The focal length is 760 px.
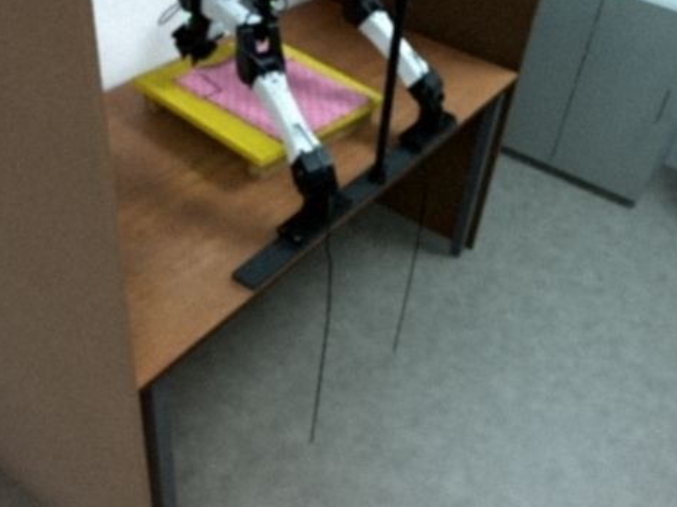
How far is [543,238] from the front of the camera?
9.649 feet

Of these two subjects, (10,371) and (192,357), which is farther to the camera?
(192,357)

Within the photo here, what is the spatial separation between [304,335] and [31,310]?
1.170 m

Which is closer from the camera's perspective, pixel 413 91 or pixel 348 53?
pixel 413 91

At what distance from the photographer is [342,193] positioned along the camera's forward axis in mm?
1771

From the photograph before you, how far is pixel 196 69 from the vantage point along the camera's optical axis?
2008 millimetres

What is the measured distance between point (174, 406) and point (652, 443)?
140.9 cm

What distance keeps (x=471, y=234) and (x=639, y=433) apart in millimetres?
907

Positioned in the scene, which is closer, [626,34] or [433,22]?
[433,22]

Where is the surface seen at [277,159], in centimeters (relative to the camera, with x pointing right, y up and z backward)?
(-14.5, 22.4, -181.6)

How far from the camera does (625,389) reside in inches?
94.56

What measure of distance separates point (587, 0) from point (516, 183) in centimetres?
79.1

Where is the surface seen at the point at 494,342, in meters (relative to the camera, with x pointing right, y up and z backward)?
(0.518, -0.293, -2.504)

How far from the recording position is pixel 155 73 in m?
1.979

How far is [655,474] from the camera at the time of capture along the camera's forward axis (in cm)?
217.3

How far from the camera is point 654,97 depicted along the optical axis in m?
2.835

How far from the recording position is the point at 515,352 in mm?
2478
